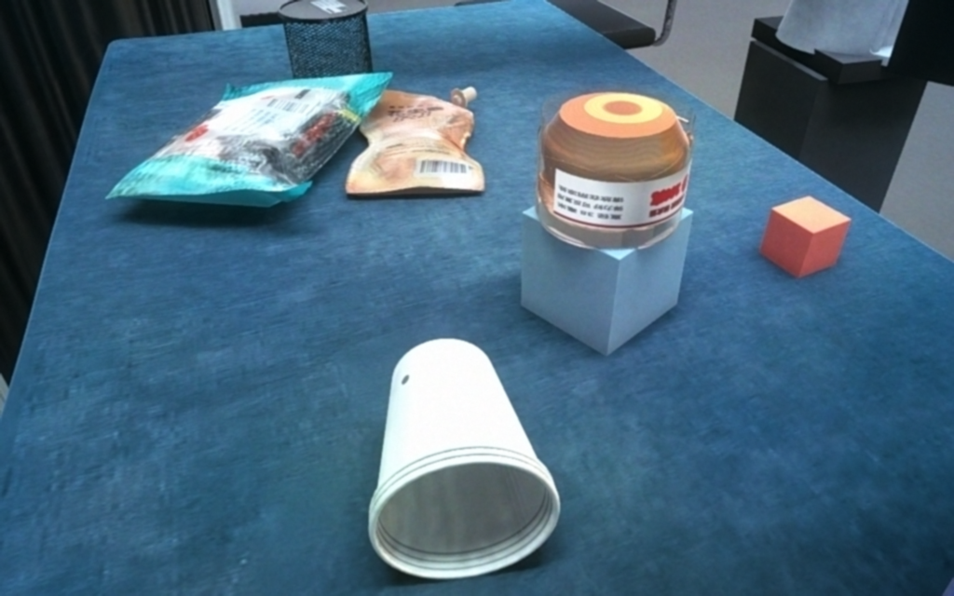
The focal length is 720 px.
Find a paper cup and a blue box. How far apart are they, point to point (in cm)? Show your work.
Paper cup: pixel (402, 507), depth ≈ 31.4 cm
Blue box: pixel (590, 278), depth ≈ 39.1 cm
Difference in the image plane ≈ 13.9 cm
Depth difference = 39.1 − 31.4 = 7.7 cm
Total distance = √(difference in the image plane² + depth difference²) = √(13.9² + 7.7²) = 15.9 cm
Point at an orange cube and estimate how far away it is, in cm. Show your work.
Position in the image: (789, 242)
Edge pixels: (766, 224), (840, 250)
Span in pixels = √((840 − 766)² + (250 − 224)²) = 78 px
Physical span ≈ 4.9 cm
Distance from the camera = focal length × physical span ÷ span in pixels = 720 × 4.9 ÷ 78 = 45.2 cm
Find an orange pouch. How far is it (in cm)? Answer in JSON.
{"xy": [437, 134], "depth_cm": 62.4}
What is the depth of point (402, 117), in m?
0.666
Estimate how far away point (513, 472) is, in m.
0.324
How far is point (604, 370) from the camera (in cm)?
40.0
